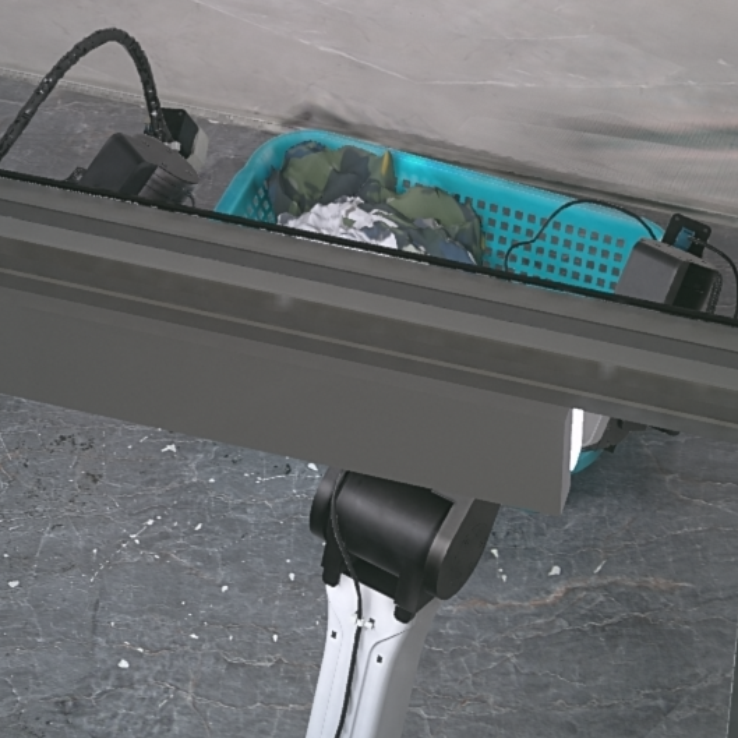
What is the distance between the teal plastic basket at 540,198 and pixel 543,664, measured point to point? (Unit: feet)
~1.3 feet.
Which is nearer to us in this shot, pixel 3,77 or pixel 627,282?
Pixel 627,282.
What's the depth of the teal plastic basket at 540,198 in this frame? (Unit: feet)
~7.6 feet.
